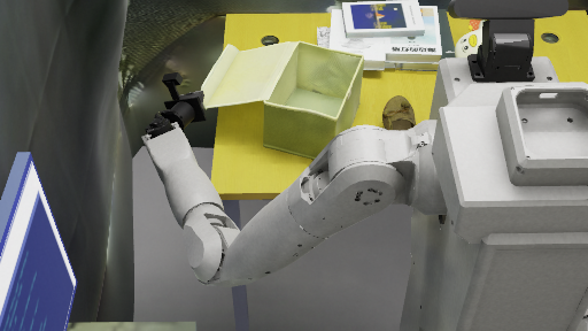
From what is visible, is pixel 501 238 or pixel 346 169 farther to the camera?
pixel 346 169

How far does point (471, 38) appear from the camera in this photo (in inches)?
86.16

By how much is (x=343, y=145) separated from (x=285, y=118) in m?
0.725

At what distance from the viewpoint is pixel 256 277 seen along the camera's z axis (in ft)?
4.570

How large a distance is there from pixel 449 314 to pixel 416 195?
0.634 ft

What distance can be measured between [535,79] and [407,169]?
250 millimetres

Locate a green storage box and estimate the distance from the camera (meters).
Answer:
(299,77), 2.147 meters

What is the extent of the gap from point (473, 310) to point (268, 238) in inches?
15.26

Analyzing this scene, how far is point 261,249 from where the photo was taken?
4.350ft

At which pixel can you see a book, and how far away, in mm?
(404, 10), 2276 mm

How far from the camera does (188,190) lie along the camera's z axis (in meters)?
1.578

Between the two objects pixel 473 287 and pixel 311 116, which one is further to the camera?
pixel 311 116

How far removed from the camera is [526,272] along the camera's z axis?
3.355 feet

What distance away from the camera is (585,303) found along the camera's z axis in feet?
3.528

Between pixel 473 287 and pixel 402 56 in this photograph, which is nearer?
pixel 473 287

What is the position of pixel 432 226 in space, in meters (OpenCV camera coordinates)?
(0.241, 0.107, 1.305)

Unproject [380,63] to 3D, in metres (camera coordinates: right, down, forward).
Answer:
(0.252, -0.295, 2.175)

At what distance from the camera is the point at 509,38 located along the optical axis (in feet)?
3.736

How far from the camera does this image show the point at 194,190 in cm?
157.6
